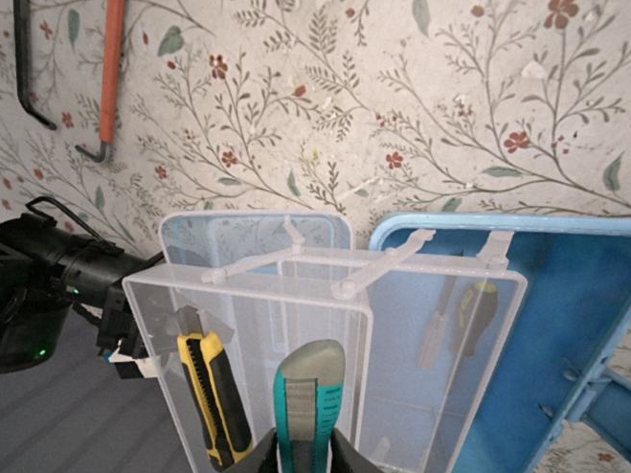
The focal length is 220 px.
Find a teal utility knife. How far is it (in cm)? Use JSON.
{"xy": [323, 364], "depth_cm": 9.2}
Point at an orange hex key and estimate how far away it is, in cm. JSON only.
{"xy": [114, 8], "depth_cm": 19.0}
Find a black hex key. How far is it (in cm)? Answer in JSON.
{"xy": [22, 36], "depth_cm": 22.2}
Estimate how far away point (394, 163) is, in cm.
19.2
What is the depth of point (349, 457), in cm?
9.4
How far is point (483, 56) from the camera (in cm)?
15.5
